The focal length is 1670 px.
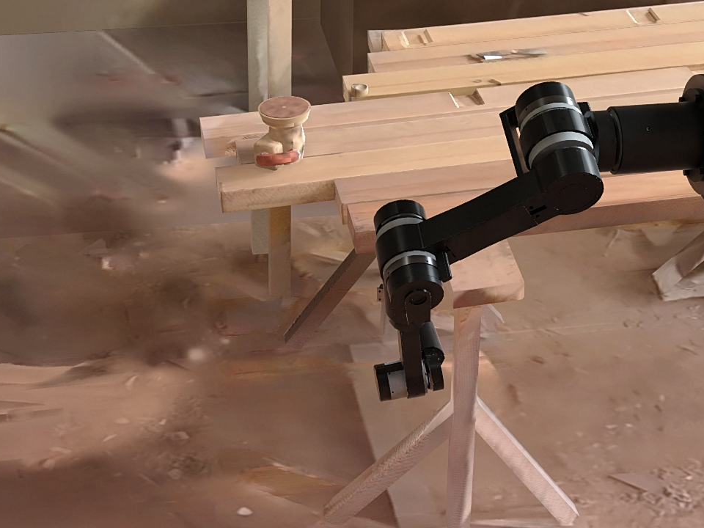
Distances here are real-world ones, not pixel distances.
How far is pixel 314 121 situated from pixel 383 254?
1.090 metres

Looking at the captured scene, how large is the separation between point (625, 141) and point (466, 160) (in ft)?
3.058

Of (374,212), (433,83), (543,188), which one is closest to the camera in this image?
(543,188)

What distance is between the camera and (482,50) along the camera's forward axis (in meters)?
3.592

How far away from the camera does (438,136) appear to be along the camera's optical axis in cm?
325.7

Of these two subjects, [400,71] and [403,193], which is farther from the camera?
[400,71]

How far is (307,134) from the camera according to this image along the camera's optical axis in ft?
10.765

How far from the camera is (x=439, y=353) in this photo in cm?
266.6

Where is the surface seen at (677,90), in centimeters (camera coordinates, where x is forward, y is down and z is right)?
(340.9, -35.3, 66.1)

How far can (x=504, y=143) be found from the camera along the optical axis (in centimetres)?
322.1

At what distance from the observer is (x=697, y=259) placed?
163.67 inches

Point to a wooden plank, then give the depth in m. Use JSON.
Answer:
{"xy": [503, 31], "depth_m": 3.675}

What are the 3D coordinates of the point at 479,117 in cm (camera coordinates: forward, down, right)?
(331.9, -29.0, 25.4)

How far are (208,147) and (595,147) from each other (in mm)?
1202

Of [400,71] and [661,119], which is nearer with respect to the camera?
[661,119]

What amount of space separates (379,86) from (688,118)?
126.9cm

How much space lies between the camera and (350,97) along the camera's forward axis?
3419 mm

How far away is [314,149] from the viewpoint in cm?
322.4
